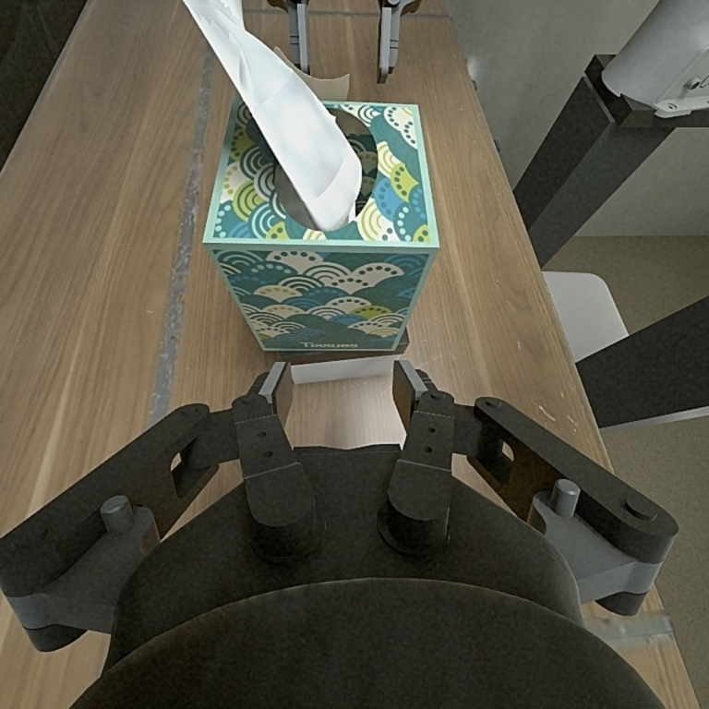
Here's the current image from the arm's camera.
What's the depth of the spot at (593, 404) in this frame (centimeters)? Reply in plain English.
The depth of the spot at (593, 404) is 62.9 centimeters.
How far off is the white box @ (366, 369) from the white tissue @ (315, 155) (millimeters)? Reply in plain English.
The real-world distance between the white tissue @ (315, 155) and the white box @ (366, 369) is approximately 212 millimeters.
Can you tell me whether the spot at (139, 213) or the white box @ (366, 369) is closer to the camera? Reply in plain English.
The spot at (139, 213) and the white box @ (366, 369) differ in depth, and the closer of them is the white box @ (366, 369).
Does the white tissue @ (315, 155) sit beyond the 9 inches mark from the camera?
nope
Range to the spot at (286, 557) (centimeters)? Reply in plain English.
The spot at (286, 557) sits 5.6 centimeters from the camera.
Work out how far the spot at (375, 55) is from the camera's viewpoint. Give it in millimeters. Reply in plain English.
The spot at (375, 55) appears at a camera distance of 594 millimeters.
